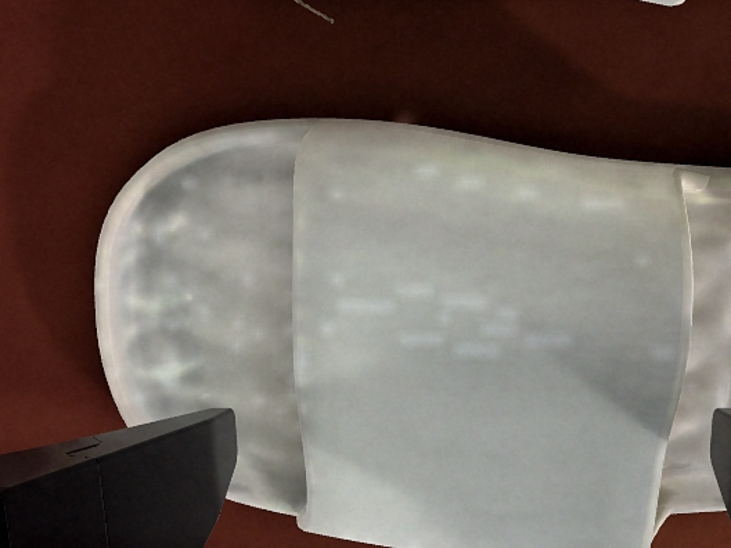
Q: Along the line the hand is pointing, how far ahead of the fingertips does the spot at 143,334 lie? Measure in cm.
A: about 3.6 centimetres
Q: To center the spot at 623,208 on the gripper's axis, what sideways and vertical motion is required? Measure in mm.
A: 26 millimetres right / 40 millimetres up
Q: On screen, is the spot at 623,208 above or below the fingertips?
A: above
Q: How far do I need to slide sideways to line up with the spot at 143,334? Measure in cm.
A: 7.2 centimetres left
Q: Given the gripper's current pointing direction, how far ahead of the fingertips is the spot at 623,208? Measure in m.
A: about 0.006 metres
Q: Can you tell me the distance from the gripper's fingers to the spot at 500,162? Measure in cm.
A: about 4.9 centimetres
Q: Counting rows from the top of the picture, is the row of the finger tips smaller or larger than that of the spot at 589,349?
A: larger
